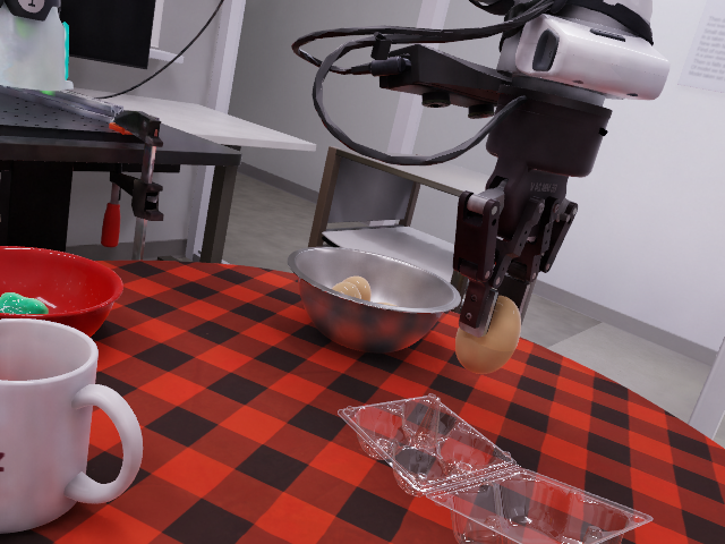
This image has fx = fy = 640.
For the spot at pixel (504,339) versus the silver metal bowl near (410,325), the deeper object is the silver metal bowl near (410,325).
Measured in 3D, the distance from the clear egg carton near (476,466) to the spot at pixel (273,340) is 27.9cm.
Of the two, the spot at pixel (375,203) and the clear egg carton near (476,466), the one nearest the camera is the clear egg carton near (476,466).
